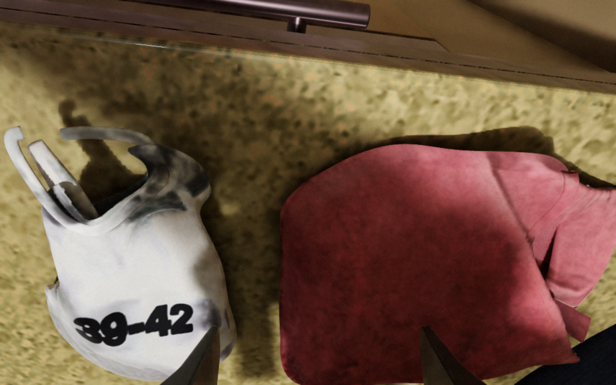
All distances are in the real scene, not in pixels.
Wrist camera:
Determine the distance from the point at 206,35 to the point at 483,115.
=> About 11.6 cm.
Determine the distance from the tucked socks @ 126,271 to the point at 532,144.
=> About 17.3 cm.
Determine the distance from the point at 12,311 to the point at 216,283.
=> About 10.9 cm.
